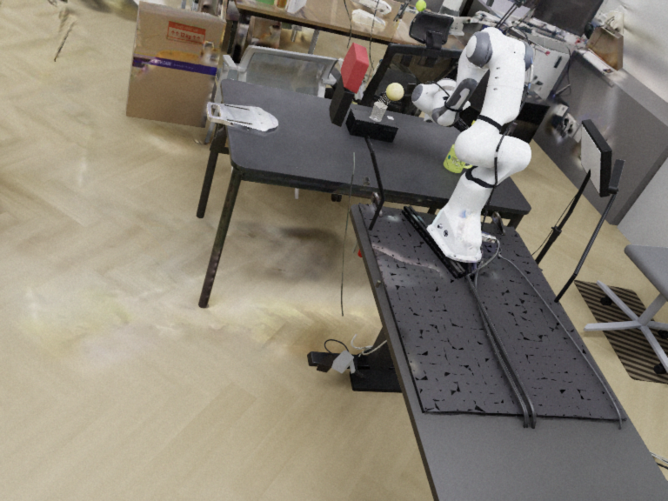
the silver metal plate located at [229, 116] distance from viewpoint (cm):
245
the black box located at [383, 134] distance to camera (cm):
271
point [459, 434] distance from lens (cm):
157
